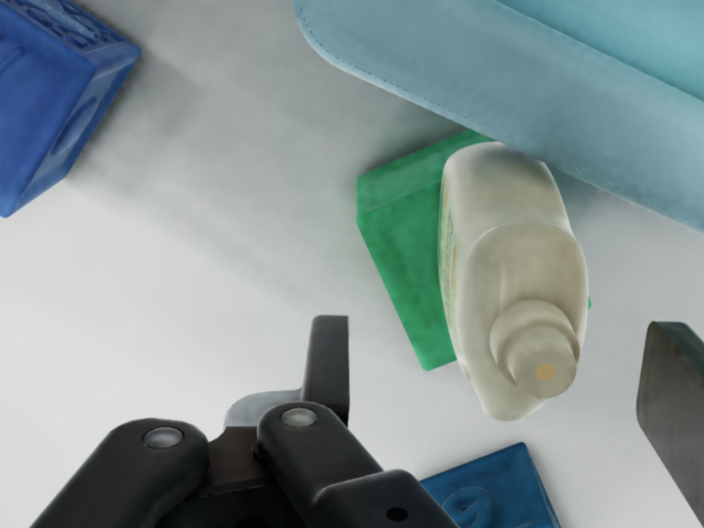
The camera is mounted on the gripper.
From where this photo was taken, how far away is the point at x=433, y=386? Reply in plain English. Roughly 32.7 centimeters from the viewpoint.
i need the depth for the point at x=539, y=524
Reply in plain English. Somewhere near 28.6 centimeters.
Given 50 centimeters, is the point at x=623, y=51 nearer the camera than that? yep
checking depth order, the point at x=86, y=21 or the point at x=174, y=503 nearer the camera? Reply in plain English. It looks like the point at x=174, y=503 is nearer.
